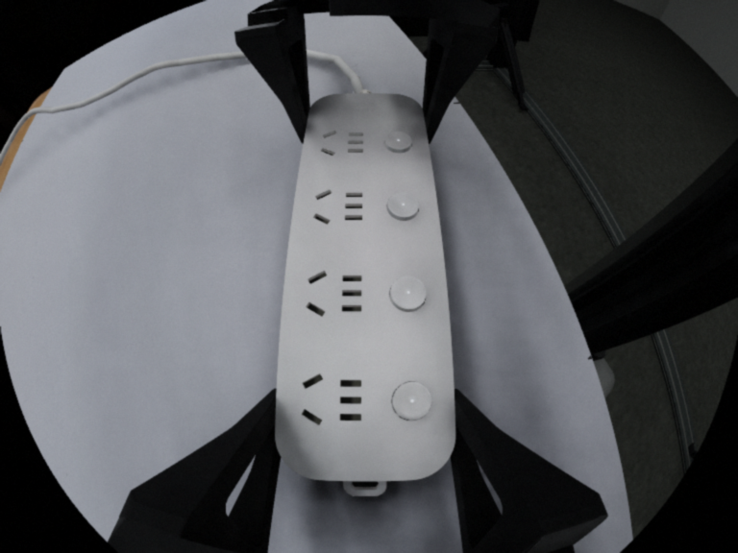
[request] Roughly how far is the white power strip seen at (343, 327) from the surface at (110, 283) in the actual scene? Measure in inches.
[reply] 6.4 inches.
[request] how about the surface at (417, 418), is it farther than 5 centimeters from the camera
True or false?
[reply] True.
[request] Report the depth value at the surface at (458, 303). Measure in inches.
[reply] 6.5 inches.
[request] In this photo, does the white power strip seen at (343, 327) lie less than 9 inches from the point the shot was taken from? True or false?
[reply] True.
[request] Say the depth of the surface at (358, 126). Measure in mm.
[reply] 169 millimeters.
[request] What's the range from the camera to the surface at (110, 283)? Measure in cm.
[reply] 16.7 centimeters.
